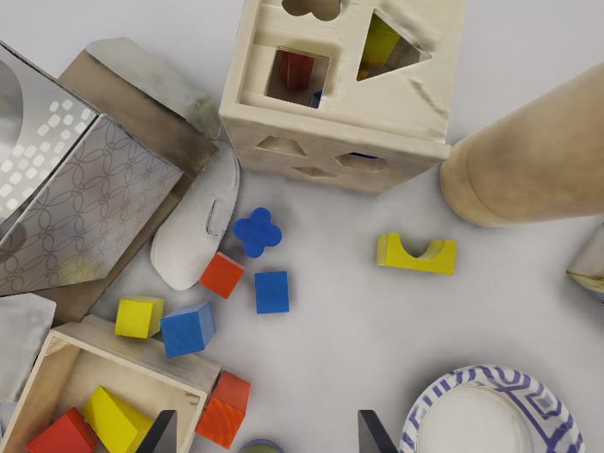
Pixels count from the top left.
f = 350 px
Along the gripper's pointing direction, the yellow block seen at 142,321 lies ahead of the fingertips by one hundred fifty-five millimetres.
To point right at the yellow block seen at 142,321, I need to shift one hundred ten millimetres to the left and eight millimetres up.
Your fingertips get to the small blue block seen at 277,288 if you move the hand six millimetres to the right, thirty-four millimetres up and one hundred sixty-eight millimetres forward.
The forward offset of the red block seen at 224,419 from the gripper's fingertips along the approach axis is one hundred twenty-five millimetres.
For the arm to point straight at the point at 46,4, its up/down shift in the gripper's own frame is three hundred twenty-six millimetres up.
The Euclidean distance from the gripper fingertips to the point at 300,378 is one hundred ninety-three millimetres.
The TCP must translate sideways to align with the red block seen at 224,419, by thirty-five millimetres to the left.
